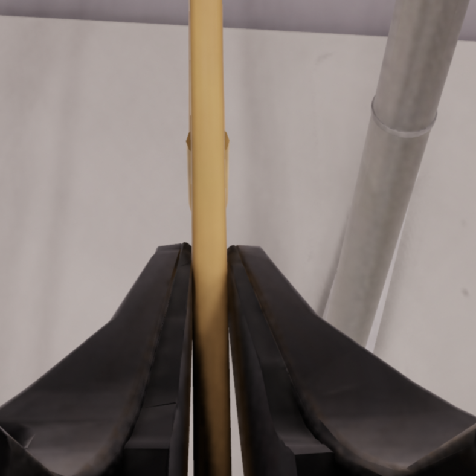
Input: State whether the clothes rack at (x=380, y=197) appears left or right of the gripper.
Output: right
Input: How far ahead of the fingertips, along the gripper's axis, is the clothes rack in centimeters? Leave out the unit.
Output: 12.7
